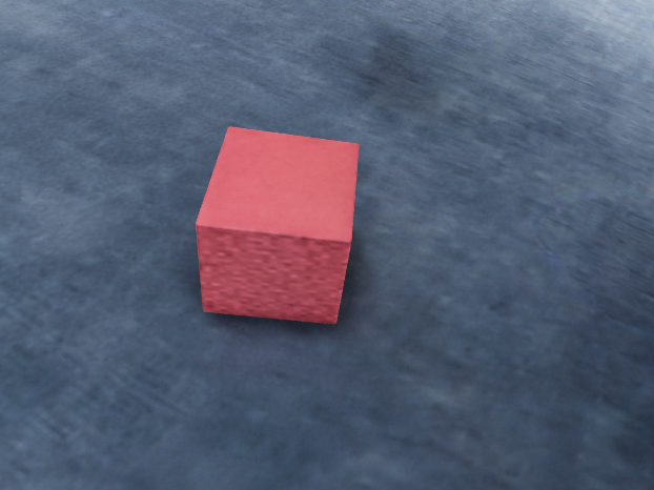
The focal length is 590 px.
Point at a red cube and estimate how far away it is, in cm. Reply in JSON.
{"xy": [250, 238], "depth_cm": 13.4}
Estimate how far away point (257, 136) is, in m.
0.15
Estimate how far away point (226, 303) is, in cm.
15.1
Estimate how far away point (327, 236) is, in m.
0.14
